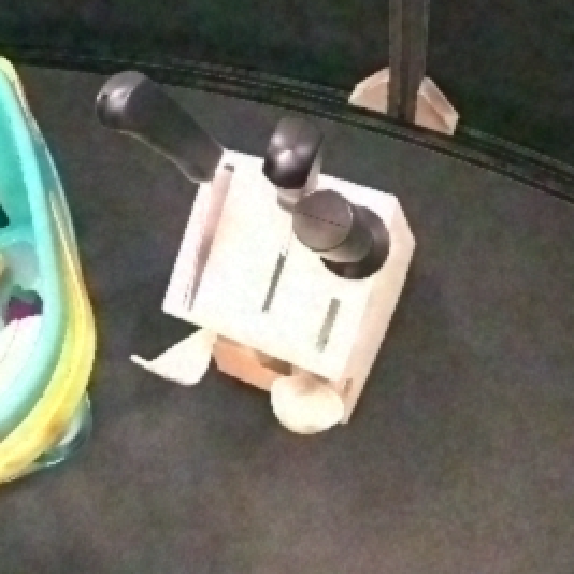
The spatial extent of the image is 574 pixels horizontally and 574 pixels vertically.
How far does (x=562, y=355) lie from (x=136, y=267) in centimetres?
26.3

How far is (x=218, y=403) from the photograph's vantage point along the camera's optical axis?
0.28 metres

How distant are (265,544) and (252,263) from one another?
0.14 metres

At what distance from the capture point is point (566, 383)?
278 mm

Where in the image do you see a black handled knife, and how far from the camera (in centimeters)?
[282, 158], 12.2 centimeters

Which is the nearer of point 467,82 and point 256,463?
point 256,463

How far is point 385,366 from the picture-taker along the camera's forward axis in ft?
0.94

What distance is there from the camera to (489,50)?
30.8cm

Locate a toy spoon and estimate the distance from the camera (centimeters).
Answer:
[312, 398], 20.6 centimeters

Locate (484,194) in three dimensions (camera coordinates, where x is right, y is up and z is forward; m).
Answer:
(0.135, 0.062, 0.347)

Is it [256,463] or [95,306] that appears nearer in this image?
[256,463]

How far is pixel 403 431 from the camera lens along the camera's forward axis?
0.27 meters

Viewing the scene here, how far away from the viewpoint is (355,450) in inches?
10.43

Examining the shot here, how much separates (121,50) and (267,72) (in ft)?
0.46

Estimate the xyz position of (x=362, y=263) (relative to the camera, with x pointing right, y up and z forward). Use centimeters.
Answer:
(2.4, 0.7, 16.9)

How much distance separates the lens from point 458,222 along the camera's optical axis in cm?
33.6

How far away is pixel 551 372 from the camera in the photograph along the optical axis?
282 mm

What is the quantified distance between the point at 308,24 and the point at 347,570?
0.34m
